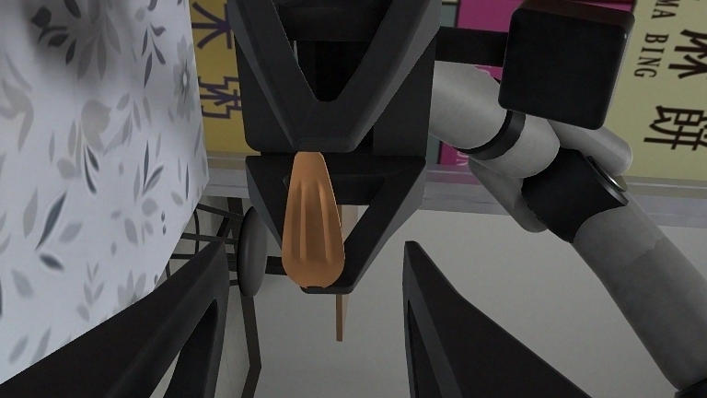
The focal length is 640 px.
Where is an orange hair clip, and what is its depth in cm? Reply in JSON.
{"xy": [317, 234], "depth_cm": 17.5}
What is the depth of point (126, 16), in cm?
47.1
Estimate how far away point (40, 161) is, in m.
0.37
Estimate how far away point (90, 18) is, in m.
0.42
